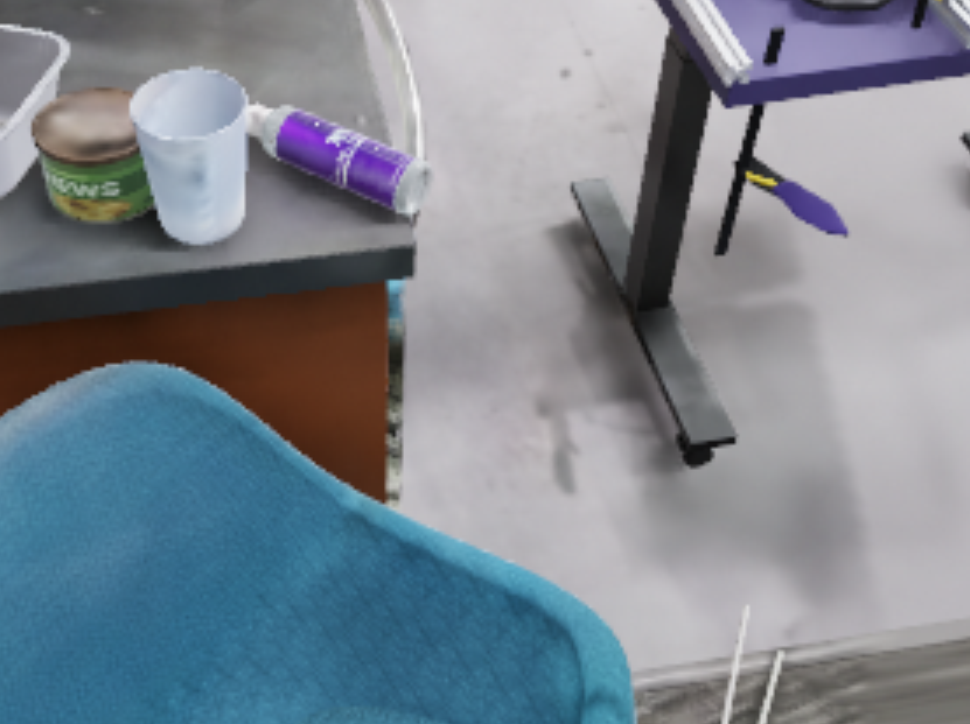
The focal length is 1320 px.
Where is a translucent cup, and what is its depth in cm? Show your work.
Pixel: (169, 120)
Edge pixels: (189, 70), (189, 240)
Apparent size = 240 − 70 = 170 px
True size ≈ 13.7 cm
Distance from the camera = focal length × true size ÷ apparent size = 1320 × 13.7 ÷ 170 = 106.4 cm
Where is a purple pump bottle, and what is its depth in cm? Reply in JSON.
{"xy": [358, 169], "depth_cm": 109.2}
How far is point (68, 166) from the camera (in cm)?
105.6
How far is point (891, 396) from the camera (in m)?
2.061
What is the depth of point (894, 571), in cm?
183.3
